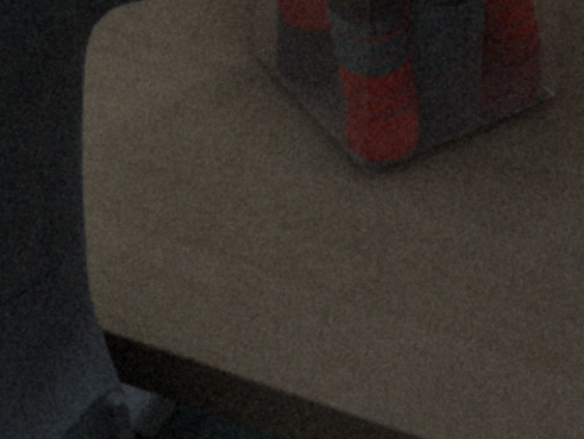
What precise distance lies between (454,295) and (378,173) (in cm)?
7.0

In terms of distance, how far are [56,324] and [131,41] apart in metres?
0.299

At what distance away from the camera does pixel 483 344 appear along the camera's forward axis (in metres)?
1.847

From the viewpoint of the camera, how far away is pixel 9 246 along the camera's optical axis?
1643 mm

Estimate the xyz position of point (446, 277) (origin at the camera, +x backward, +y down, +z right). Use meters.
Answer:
(-1.873, 0.021, 0.055)

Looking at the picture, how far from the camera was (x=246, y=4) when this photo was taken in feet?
6.503

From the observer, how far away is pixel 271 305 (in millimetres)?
1861

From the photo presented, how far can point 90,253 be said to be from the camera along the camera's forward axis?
74.05 inches

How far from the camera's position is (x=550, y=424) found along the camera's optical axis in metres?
1.818

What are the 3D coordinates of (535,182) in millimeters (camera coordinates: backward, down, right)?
(-1910, -14, 89)

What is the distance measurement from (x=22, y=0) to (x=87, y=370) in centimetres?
20.7

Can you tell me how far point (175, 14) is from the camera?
197.8 cm

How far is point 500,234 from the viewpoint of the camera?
188.9 cm

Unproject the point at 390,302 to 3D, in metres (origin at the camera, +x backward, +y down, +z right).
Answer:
(-1.863, 0.030, 0.035)

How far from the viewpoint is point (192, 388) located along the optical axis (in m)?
1.852

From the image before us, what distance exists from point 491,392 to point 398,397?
33 millimetres
